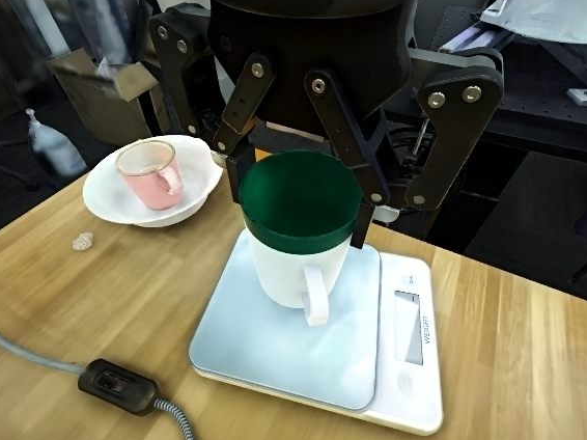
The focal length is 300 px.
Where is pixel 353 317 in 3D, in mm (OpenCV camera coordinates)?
(51, 83, 257)

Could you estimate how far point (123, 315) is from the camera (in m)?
0.290

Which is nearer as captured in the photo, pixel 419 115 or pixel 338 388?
pixel 338 388

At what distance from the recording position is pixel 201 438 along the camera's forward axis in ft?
0.743

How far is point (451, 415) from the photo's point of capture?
233 millimetres

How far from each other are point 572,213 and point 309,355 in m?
1.645

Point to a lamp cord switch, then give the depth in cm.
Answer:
[121,386], 23.1 cm

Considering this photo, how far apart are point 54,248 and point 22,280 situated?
0.141 ft

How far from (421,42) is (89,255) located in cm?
64.9

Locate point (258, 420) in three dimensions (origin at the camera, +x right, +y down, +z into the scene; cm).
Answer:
(-2.6, 15.4, 23.3)

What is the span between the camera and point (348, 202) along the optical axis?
201 mm

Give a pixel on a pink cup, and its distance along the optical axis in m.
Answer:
[149, 185], 0.331 m

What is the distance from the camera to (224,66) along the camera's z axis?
0.415 ft

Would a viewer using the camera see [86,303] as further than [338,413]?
Yes

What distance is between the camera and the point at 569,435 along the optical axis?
8.81 inches

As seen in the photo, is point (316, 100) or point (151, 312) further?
point (151, 312)

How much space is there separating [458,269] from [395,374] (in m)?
0.143

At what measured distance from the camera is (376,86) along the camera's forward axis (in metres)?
0.104

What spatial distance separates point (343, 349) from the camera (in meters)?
0.240
